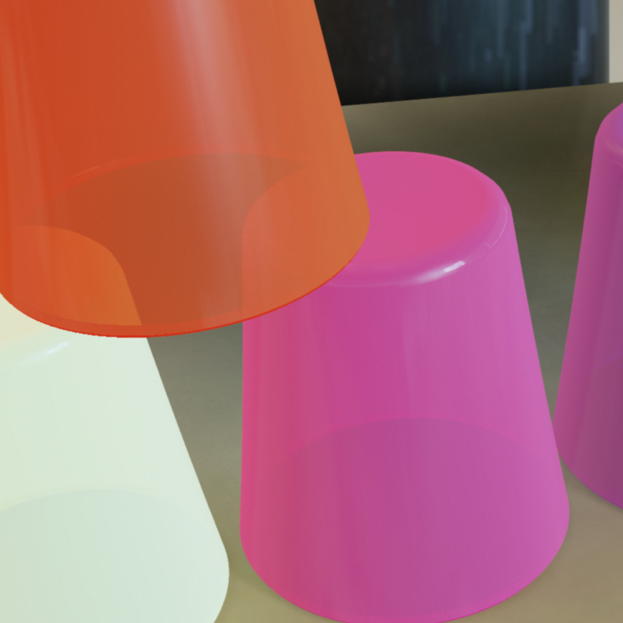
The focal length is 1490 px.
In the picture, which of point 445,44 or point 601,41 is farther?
point 601,41

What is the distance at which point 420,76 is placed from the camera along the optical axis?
59.1cm

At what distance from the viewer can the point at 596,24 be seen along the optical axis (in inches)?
24.42

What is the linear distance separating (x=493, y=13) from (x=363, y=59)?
0.054 metres

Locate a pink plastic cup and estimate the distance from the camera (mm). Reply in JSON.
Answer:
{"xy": [400, 397], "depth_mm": 303}

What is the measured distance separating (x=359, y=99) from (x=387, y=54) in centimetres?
2.4

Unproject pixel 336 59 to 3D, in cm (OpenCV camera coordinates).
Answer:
(1.0, -10.1, 59.8)

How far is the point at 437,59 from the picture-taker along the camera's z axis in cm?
58.7

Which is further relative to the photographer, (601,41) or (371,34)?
(601,41)

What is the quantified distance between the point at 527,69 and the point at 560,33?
0.79 inches

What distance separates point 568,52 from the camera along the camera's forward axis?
0.608m

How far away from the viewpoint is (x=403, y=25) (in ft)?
1.905

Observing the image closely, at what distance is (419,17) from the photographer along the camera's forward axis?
57.8cm

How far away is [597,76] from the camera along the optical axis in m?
0.633

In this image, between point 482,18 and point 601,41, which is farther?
point 601,41

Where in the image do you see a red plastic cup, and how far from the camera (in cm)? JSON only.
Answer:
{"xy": [107, 199], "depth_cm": 26.8}

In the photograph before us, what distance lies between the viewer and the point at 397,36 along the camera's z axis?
0.583 metres

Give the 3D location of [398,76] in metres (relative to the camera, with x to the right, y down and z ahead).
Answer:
(0.034, -0.093, 0.592)

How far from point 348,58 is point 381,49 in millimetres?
15
